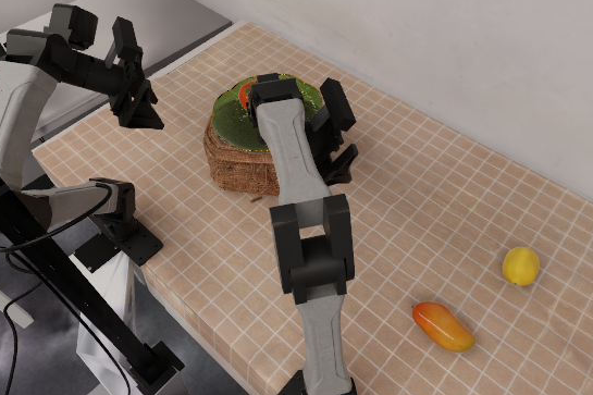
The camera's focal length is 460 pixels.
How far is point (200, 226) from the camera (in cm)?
104.0
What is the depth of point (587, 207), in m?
1.057
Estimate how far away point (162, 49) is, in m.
1.500
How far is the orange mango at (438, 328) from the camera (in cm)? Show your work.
Physical span ≈ 6.2 cm
Edge pixels: (429, 338), (453, 315)
Span in the image = √((453 − 429)² + (338 − 315)²) = 33 px
Depth = focal length × physical span / span in the image = 460 × 6.2 / 33 = 86.4 cm
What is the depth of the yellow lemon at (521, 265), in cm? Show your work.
Physical span ≈ 7.7 cm
Edge pixels: (521, 247), (521, 286)
Span in the image = 286 − 247 = 39 px
Depth = focal length × physical span / span in the image = 460 × 7.7 / 39 = 90.8 cm
